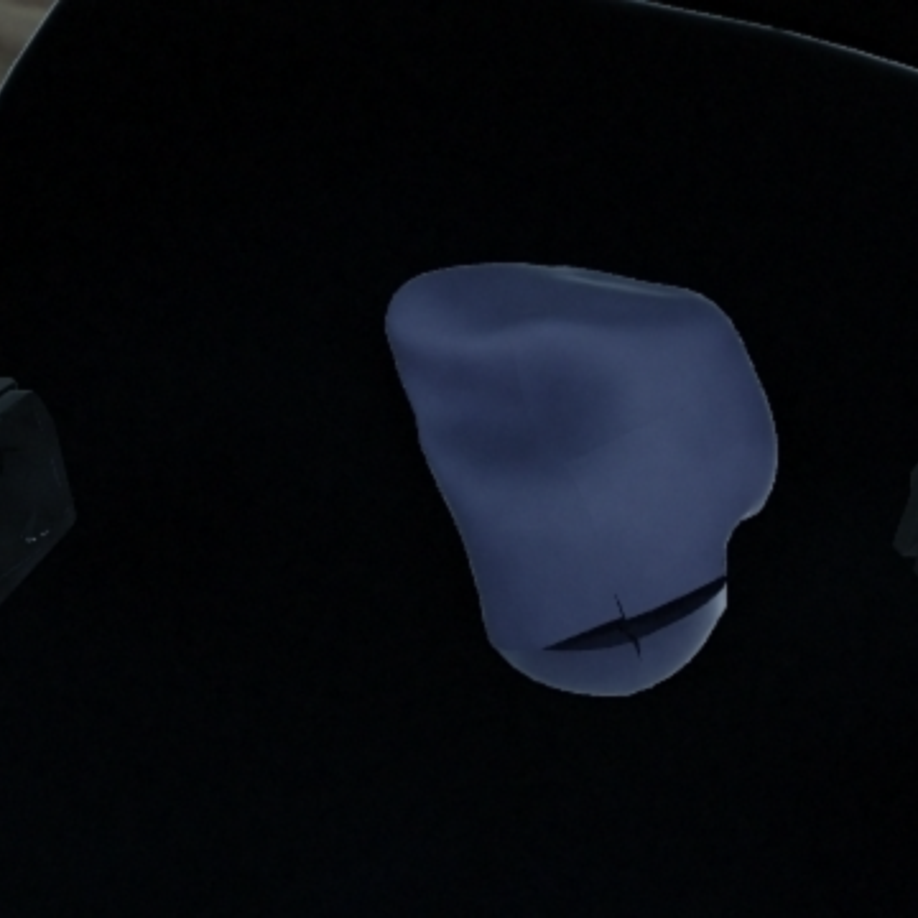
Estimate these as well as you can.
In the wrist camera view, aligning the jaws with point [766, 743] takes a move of 97 mm to the right and 175 mm down.
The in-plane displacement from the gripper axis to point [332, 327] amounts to 67 mm to the left and 62 mm down.
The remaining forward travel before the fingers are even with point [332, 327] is 225 mm.
